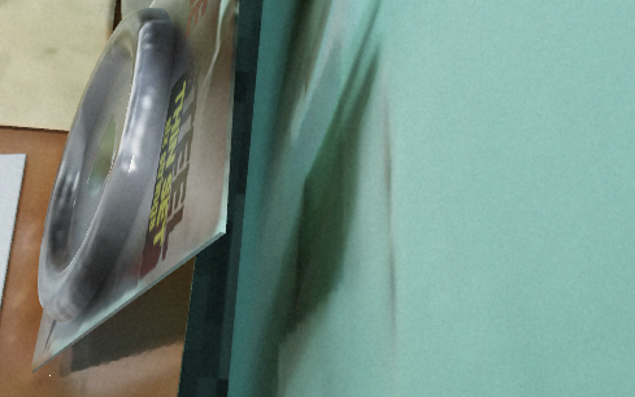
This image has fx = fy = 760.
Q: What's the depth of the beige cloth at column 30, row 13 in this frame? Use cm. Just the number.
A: 34.8
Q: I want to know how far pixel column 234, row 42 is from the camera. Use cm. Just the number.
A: 17.7
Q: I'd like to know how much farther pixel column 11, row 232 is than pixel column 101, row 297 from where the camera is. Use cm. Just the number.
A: 9.2
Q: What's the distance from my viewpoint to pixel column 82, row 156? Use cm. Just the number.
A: 28.2
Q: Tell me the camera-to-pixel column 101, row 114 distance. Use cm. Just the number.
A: 27.3
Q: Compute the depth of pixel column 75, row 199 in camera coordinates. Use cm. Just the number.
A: 27.3
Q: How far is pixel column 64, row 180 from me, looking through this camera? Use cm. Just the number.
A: 28.2
